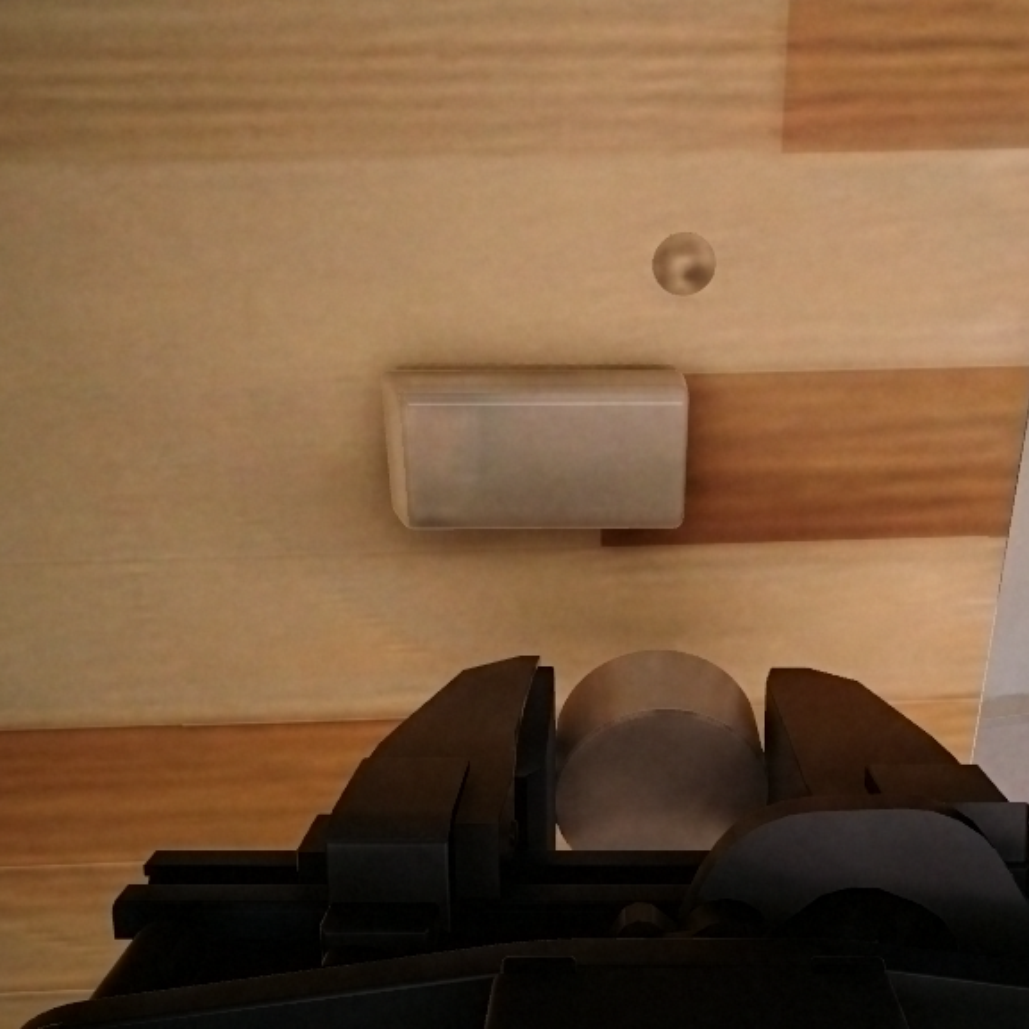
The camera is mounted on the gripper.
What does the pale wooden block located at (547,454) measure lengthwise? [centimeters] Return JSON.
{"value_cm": 4.2}
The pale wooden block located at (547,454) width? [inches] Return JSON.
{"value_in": 0.9}
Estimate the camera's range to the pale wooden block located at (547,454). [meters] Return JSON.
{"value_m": 0.153}
